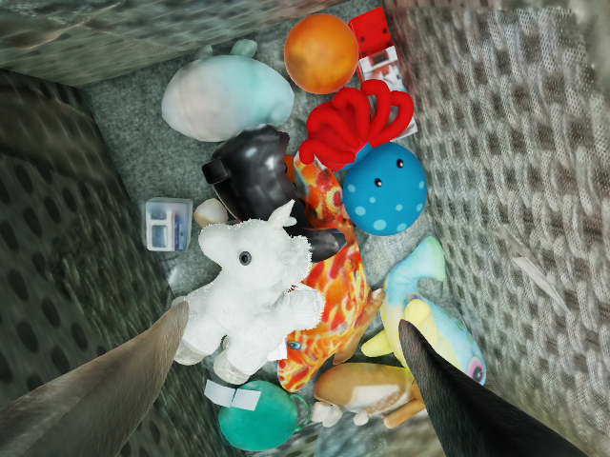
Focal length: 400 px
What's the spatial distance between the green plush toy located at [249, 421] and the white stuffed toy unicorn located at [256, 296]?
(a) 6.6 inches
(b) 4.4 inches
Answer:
a
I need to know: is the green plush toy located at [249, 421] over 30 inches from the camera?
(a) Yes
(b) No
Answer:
b
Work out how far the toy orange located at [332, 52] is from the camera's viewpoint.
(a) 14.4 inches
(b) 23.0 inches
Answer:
a
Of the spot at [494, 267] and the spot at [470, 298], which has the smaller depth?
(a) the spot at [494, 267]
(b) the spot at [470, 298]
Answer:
a
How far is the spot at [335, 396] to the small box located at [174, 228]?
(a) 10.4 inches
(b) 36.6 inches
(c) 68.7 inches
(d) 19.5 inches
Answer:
a
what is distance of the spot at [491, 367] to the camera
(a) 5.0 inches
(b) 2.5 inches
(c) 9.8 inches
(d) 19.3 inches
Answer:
d
